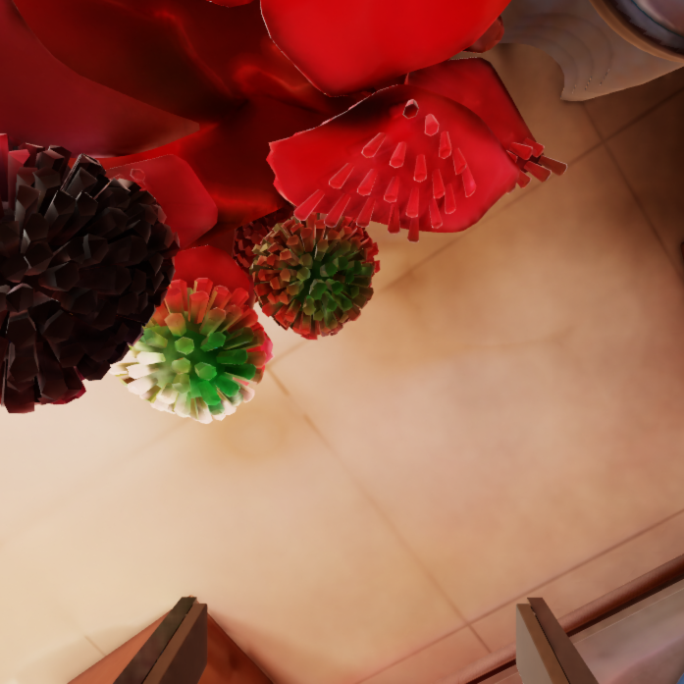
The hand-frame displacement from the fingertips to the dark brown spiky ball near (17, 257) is 133 mm left, 98 mm up and 73 mm forward.
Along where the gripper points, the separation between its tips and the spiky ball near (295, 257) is 243 mm.
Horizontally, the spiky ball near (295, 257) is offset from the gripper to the left.
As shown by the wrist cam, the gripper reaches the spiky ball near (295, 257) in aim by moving up.
